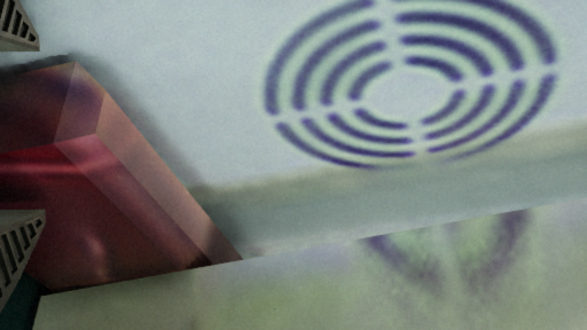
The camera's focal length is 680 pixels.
(1) depth check: the point at (102, 112) vs the point at (467, 117), which is farther
[A] the point at (102, 112)
[B] the point at (467, 117)
Solution: B
(2) How far off is the point at (500, 323) from the point at (432, 259)?
[A] 4.0 inches
[B] 2.1 inches
[C] 1.1 inches
Solution: C
(3) How far from the camera would you say the point at (25, 122) is?
[A] 4.3 inches
[B] 7.4 inches
[C] 2.5 inches
Solution: B
(4) How far does the camera sit from the point at (409, 41)?
[A] 2.2 inches
[B] 7.8 inches
[C] 1.1 inches
[D] 4.1 inches
Solution: B
(5) Length of the straight line joining the point at (409, 41) and the point at (25, 122)?
[A] 7.1 inches
[B] 4.4 inches
Solution: B
(6) Find the depth of the point at (500, 323).
[A] 13.3 inches
[B] 7.7 inches
Solution: B
(7) What is the depth value of the point at (337, 257)?
[A] 33.3 inches
[B] 13.7 inches
[C] 21.4 inches
[D] 8.8 inches
Solution: D
(8) is the point at (432, 259) closer than 5 inches to the camera
[A] No
[B] Yes
Solution: A
